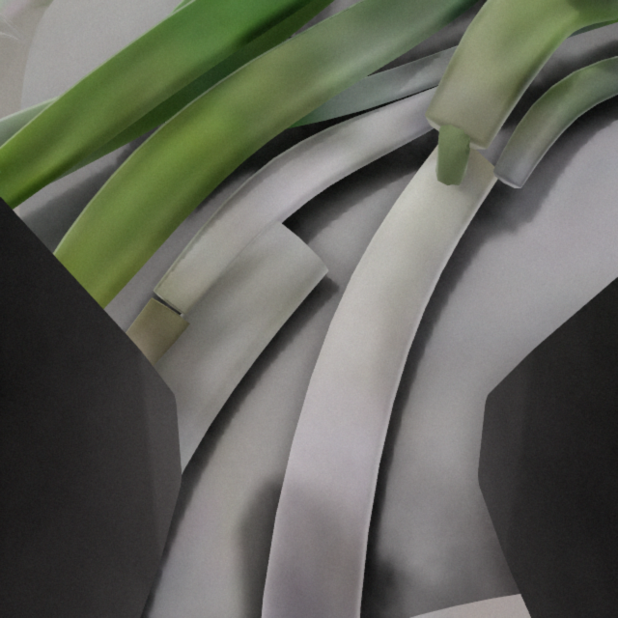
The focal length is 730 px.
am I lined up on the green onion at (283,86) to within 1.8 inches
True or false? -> true
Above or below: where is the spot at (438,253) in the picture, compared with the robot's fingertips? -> above
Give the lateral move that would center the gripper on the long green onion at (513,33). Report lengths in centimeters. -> 2.5 centimeters right
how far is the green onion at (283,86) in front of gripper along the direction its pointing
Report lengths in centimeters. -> 4.2 centimeters
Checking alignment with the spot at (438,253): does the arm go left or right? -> right
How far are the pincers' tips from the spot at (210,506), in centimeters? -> 2.9 centimeters
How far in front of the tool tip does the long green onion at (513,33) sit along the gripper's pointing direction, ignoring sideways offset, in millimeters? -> 33 millimeters
